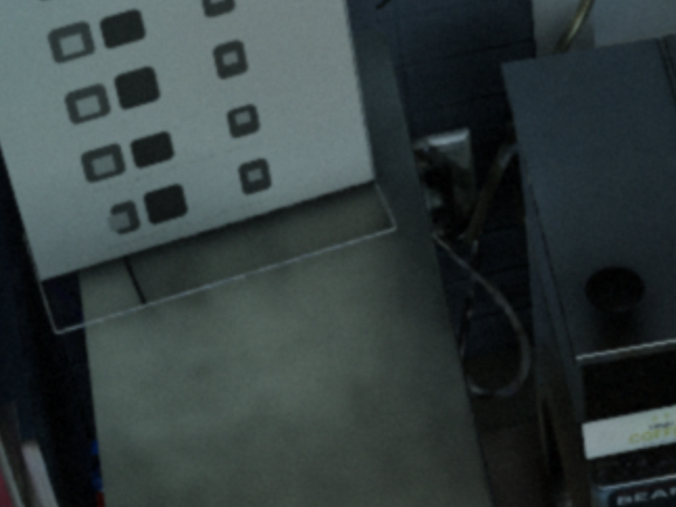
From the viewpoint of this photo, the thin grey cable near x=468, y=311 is 2.23 metres away.
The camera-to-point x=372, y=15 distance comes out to 2.09 metres.
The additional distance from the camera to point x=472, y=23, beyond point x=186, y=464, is 0.40 metres.
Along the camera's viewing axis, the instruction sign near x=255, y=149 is 1.79 metres out.
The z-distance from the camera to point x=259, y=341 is 1.77 metres.
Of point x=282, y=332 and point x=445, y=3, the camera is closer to point x=282, y=332.
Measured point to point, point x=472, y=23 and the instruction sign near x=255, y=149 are 0.37 metres apart.
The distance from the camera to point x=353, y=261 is 1.80 metres.
